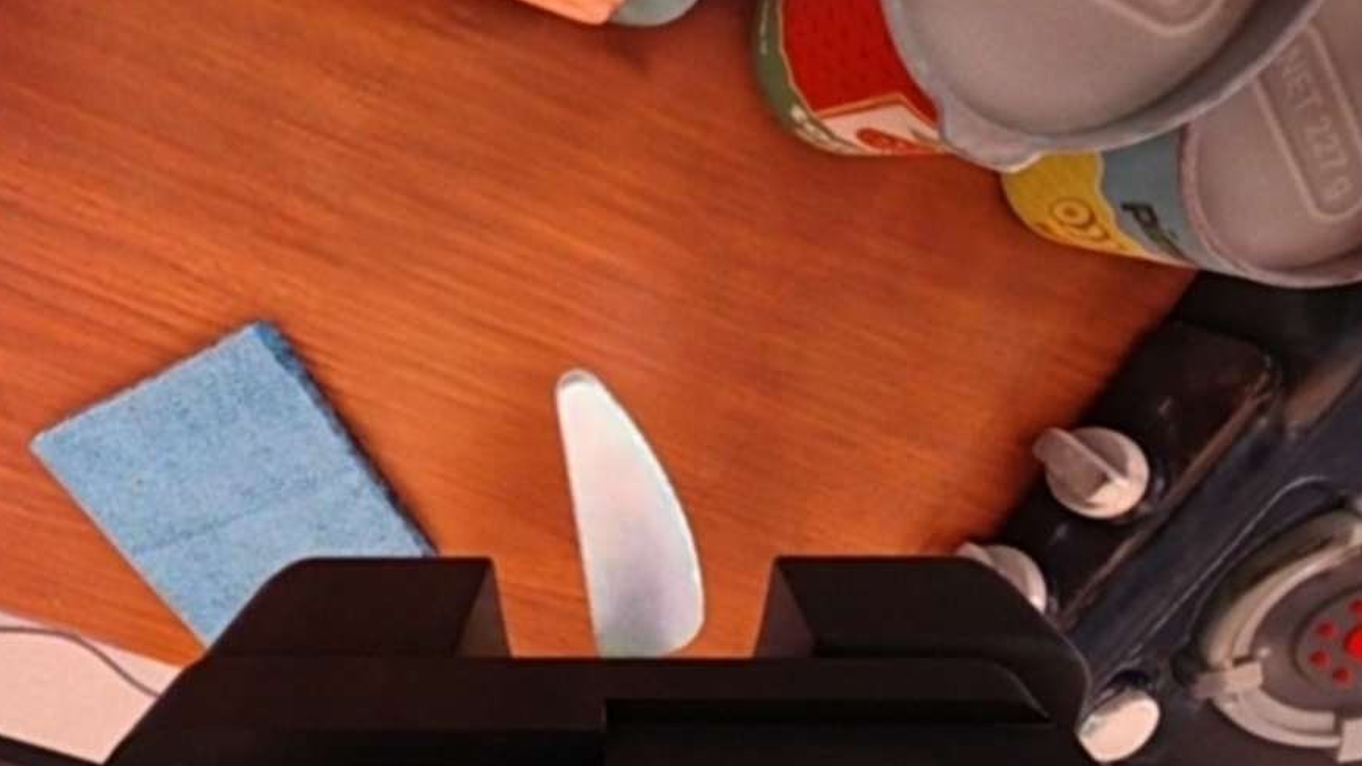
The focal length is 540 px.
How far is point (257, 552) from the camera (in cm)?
19.9
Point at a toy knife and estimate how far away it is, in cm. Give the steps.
Pixel: (630, 526)
Edge pixels: (575, 519), (678, 502)
Span in pixels = sqrt((678 - 575)**2 + (519 - 502)**2) = 104 px
True span ~ 2.4 cm
Distance from the camera = focal length * true span / span in pixels = 540 * 2.4 / 104 = 12.5 cm
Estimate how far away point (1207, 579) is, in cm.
15.2
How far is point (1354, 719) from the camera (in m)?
0.157
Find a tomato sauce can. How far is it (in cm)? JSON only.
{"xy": [834, 105], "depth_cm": 11.5}
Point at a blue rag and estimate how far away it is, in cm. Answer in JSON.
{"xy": [241, 457], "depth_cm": 18.8}
